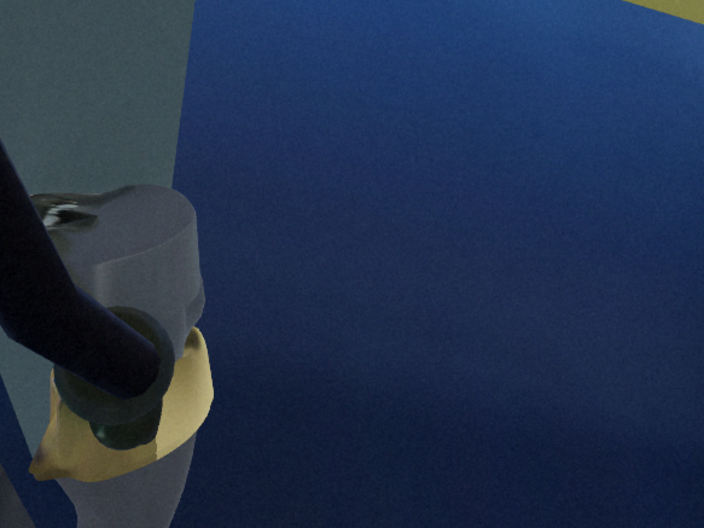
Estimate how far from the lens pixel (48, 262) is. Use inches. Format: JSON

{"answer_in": 3.3}

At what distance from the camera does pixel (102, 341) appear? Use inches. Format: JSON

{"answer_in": 3.9}

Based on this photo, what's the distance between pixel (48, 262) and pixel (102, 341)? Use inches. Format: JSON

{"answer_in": 0.7}

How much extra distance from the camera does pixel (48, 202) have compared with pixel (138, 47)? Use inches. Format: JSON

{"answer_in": 1.2}

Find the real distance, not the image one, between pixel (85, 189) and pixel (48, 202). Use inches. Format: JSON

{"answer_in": 0.5}

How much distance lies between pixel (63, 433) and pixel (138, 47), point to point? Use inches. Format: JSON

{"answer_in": 3.6}

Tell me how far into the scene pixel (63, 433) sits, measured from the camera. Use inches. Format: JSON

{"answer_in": 6.6}

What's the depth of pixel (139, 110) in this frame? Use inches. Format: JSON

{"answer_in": 5.9}

